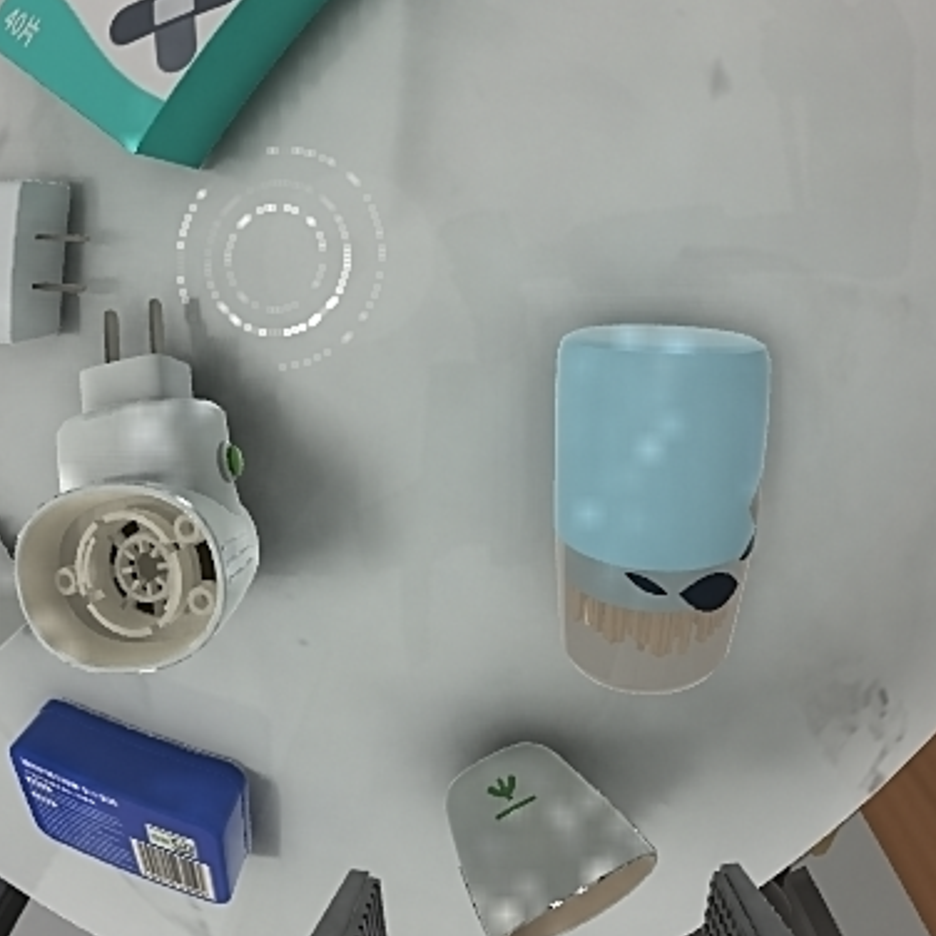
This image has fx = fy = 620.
1. How far does the hand need to go straight ahead to be even with the blue box at (155,800) in centimeters?
1.7 centimeters
2. sideways offset the blue box at (155,800) vs gripper
Report lengths in centimeters.
Left 12.3 centimeters
3. vertical offset, wrist-cam image, gripper line to the blue box at (155,800)
Report lengths in centimeters.
Up 0.4 centimeters
4. Identify whether the point at (354,765) is left or right of the gripper in the image.
Left
5. how should the end effector move to reach the point at (501,785), relative to itself
Report lengths in centimeters.
Left 1.2 centimeters, up 2.3 centimeters, forward 1.8 centimeters
